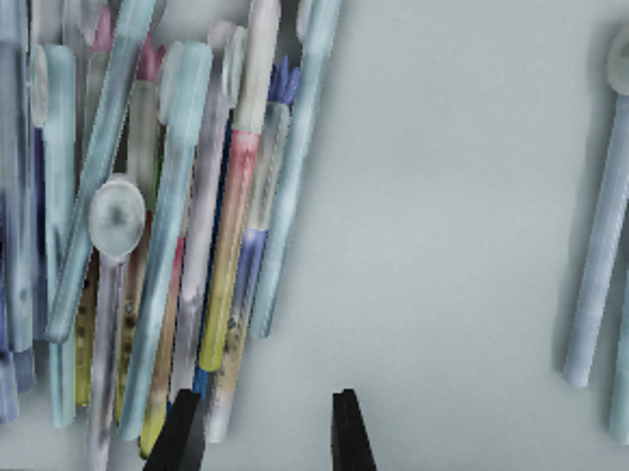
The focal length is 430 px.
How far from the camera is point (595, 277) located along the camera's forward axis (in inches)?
7.16

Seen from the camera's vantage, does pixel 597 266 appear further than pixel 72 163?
Yes

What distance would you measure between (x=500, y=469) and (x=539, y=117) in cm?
15.8

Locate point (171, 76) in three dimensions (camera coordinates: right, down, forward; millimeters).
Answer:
(-48, -53, 137)

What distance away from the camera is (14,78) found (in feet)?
0.491

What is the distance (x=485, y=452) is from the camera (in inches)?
8.14

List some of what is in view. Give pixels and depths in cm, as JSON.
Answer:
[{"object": "pale pink pen", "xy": [204, 189], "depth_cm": 15.7}, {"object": "pinkish-grey pen", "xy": [128, 225], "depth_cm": 15.5}]

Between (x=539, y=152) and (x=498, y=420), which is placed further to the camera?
(x=498, y=420)

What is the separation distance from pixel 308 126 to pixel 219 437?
13.7 centimetres

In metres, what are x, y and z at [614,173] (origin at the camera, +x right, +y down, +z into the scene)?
(0.118, -0.025, 0.173)

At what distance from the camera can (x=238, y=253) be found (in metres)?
0.168

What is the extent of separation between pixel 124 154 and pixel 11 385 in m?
0.104

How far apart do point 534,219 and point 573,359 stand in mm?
62

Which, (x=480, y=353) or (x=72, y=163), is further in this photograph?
(x=480, y=353)

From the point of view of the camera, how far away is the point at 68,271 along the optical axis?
155mm

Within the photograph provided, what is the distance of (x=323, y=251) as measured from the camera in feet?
0.602

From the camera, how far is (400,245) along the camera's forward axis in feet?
0.605

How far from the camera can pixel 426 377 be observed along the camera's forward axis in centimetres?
19.8
